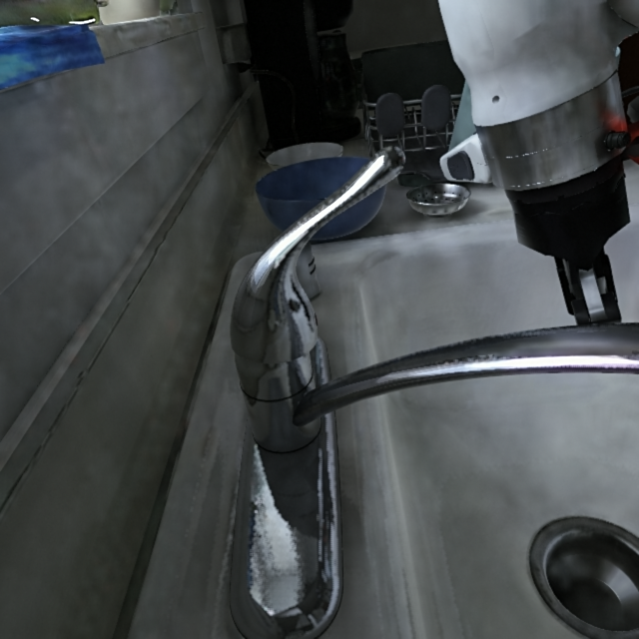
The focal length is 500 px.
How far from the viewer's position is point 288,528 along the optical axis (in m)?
0.27

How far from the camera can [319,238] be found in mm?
612

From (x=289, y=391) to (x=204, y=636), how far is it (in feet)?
0.42

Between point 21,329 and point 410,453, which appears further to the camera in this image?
point 410,453

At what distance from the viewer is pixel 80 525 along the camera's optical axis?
27.3 cm

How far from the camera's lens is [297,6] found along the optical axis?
0.89 metres

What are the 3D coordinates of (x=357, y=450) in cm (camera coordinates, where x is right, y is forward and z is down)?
(2.5, 32.8, 8.6)

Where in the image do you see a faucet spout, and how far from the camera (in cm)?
(421, 369), 21.9 cm

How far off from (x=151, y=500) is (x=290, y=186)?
19.36 inches

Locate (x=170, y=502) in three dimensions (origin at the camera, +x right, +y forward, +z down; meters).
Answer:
(-0.092, 0.309, 0.113)

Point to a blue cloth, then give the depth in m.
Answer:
(27, 46), 0.215 m

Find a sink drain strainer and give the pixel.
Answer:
(456, 195)

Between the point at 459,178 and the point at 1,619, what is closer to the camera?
the point at 1,619

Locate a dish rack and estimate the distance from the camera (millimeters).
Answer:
[391, 107], 674 millimeters

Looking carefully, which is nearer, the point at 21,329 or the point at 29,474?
the point at 29,474

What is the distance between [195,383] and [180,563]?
6.87 inches

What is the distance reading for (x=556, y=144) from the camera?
0.30 meters

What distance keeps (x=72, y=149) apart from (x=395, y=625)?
32.3 centimetres

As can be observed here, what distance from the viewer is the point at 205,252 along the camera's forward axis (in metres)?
0.58

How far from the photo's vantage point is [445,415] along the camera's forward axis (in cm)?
60.7

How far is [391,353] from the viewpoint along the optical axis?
611 millimetres
